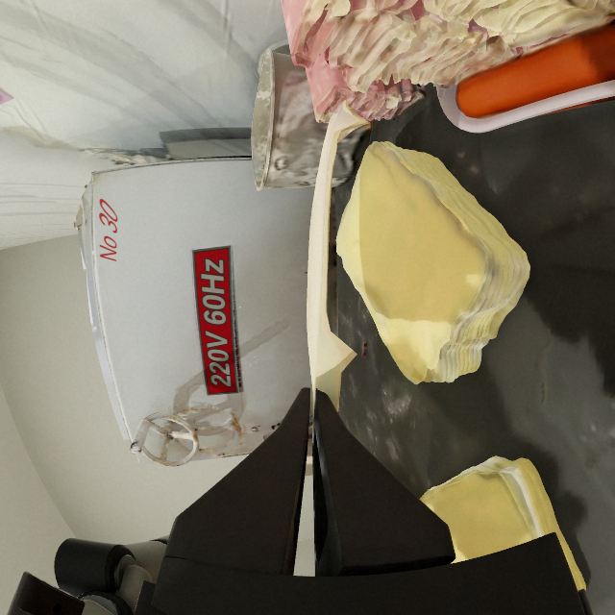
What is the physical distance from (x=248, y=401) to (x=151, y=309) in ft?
0.78

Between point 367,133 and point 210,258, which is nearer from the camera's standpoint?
point 367,133

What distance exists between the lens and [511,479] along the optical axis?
0.394 ft

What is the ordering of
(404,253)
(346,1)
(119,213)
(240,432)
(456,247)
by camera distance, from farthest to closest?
(240,432), (119,213), (404,253), (456,247), (346,1)

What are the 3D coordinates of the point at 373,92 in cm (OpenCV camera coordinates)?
(4.5, -14.7, 16.9)

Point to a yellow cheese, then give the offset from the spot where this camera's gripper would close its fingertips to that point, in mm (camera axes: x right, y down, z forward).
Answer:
(406, 267), offset (59, -60, 67)

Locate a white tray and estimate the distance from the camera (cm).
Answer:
(528, 111), 8.9 cm

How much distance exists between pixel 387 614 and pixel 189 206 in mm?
512

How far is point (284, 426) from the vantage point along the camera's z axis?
0.254 ft

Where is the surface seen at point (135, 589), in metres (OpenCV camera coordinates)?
(-0.127, 0.208, 0.129)

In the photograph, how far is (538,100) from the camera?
8.5 centimetres

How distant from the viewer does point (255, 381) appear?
53.4cm

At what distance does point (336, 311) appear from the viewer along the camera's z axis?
22.31 inches

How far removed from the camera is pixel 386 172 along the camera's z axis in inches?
7.33

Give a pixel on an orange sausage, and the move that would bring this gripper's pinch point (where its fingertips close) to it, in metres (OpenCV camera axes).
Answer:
(509,77), offset (0.092, -0.142, -0.023)

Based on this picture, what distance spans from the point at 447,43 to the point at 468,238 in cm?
9.3

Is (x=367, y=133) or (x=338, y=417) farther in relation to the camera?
(x=367, y=133)

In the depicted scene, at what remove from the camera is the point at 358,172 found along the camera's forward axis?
0.740ft

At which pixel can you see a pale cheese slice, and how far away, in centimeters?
[322,347], 10.3 centimeters

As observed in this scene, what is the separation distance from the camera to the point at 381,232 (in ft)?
0.67

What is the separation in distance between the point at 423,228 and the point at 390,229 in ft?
0.12
